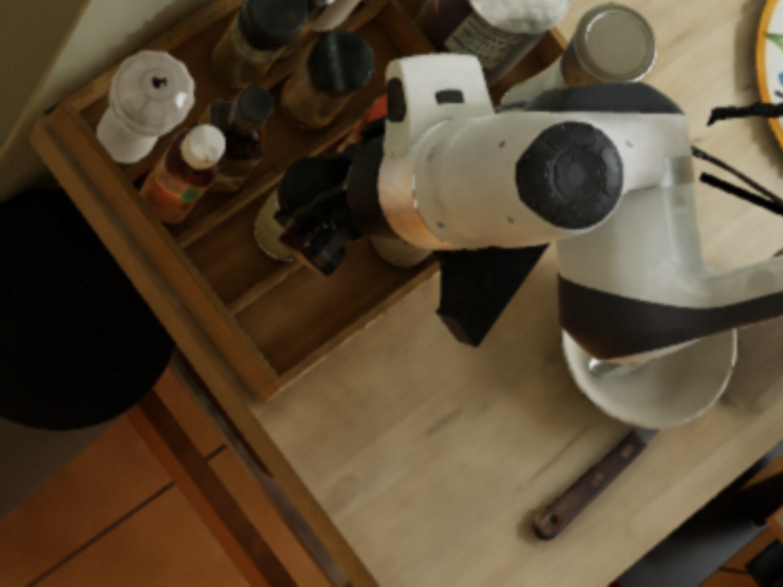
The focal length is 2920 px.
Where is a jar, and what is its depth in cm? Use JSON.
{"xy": [232, 62], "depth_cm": 218.7}
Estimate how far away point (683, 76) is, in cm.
238.4
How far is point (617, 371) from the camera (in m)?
2.260
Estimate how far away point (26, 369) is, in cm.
242.2
